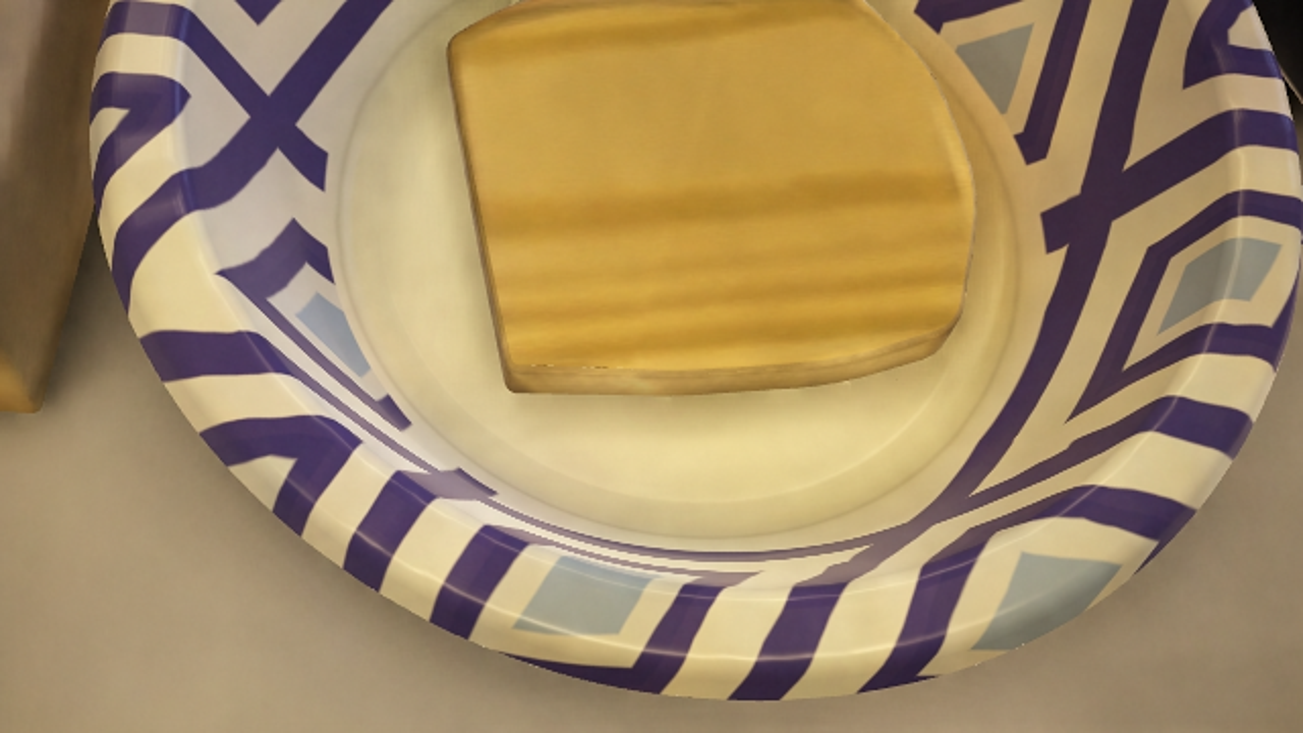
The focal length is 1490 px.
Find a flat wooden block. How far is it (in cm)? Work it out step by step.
Pixel: (642, 245)
Opposite edges: (468, 198), (976, 198)
Apparent span = 976 - 468 = 508 px
True span: about 7.3 cm
Depth = focal length * true span / apparent span = 1490 * 7.3 / 508 = 21.4 cm
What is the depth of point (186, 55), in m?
0.177
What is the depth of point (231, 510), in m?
0.192
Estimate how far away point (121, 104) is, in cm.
17.2
